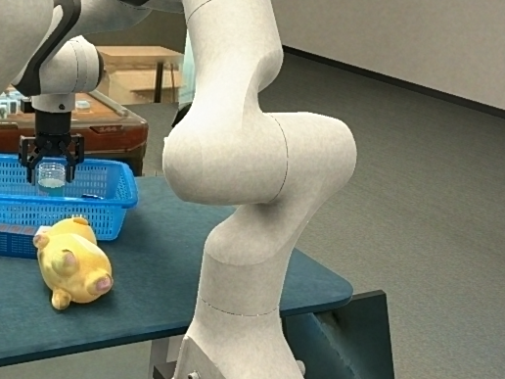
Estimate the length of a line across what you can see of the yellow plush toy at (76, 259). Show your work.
True span ≈ 11.1 cm
Opposite edges: (41, 272), (102, 250)
Span in the image = √((102 - 41)² + (272 - 250)²) = 65 px
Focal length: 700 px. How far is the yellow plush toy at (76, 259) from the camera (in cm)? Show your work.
Depth = focal length × true span / span in the image = 700 × 11.1 / 65 = 119.5 cm
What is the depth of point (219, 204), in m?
0.834
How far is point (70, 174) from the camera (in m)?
1.525
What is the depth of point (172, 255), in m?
1.422
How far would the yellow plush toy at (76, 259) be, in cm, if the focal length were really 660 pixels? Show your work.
Depth = focal length × true span / span in the image = 660 × 11.1 / 65 = 112.7 cm
